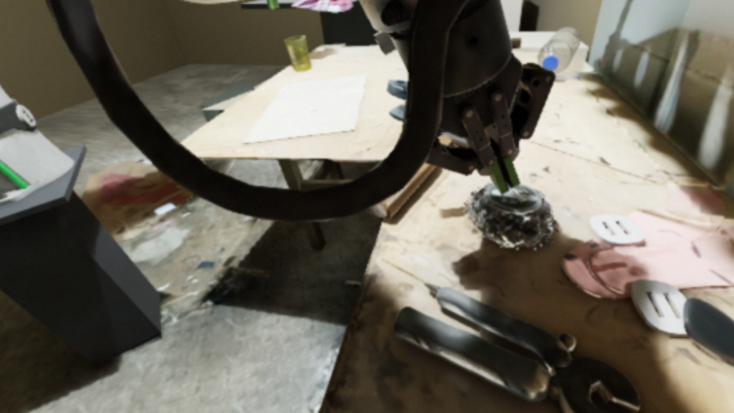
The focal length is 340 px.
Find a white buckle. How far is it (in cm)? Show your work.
Location: (670, 291)
Endpoints: (636, 308), (682, 308)
Size in pixels = 682 − 636 = 46 px
Physical size ≈ 3.5 cm
Depth = focal length × physical size ÷ size in pixels = 340 × 3.5 ÷ 46 = 25.9 cm
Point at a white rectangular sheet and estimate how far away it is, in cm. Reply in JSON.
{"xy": [332, 116], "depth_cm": 76.2}
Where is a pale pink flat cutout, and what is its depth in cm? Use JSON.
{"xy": [704, 203], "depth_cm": 37.2}
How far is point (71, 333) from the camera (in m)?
0.735
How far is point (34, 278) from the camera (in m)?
0.658
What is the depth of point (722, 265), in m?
0.296
